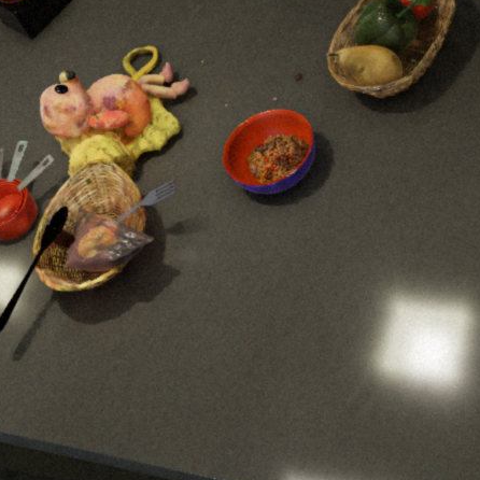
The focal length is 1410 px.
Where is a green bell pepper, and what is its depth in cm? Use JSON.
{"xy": [389, 27], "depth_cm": 201.3}
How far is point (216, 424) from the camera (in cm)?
184.7
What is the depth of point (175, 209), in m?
2.096
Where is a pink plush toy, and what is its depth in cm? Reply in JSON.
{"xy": [66, 111], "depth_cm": 213.2}
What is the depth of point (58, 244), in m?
2.079
